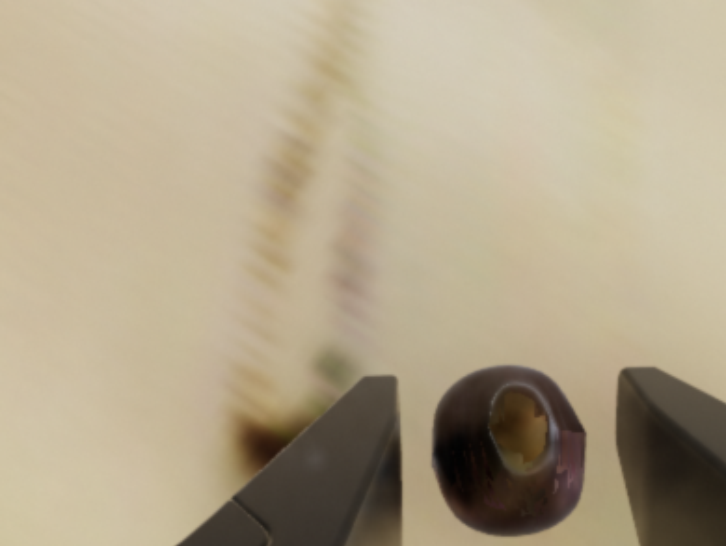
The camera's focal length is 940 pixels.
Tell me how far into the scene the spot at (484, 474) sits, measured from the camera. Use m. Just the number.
0.097
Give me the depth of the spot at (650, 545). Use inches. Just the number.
3.8
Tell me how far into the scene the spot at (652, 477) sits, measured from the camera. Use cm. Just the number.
9.4
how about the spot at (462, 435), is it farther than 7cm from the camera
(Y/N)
Y
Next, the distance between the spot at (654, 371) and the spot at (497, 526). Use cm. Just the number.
2.4
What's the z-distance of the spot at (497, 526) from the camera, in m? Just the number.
0.098
